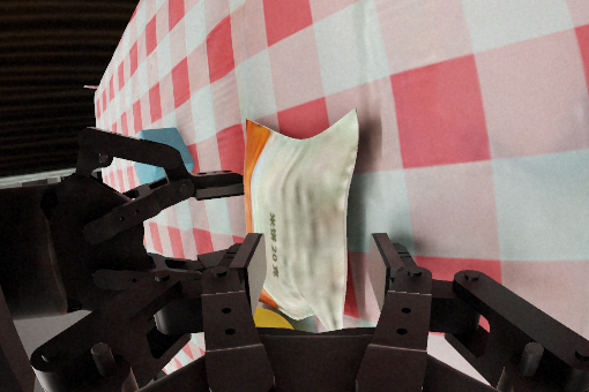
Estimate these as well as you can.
- What is the Euclidean distance from the gripper fingertips to the spot at pixel x=379, y=178? Answer in a sentence.
- The gap between the jaw tips and the spot at pixel x=379, y=178 is about 46 mm.
- does the gripper need to shift right to line up with the spot at pixel x=203, y=233
- No.
- How far must the end effector travel sideways and vertically to aim directly at the spot at pixel x=321, y=279? Answer in a sentence.
- To face the spot at pixel x=321, y=279 head-on, the hand should translate 2 mm to the right and 18 mm down.
- How much further along its pointing direction must the tool tip go to reach the level of the spot at pixel x=321, y=279? Answer in a sentence.
- Looking down the gripper's axis, the fingertips are behind the spot at pixel x=321, y=279 by 12 mm.
- How far must I push the gripper forward so the fingertips line up with the spot at pixel x=203, y=233? Answer in a sentence.
- In the pointing direction, the distance still to close between the jaws and the spot at pixel x=203, y=233 is 151 mm.
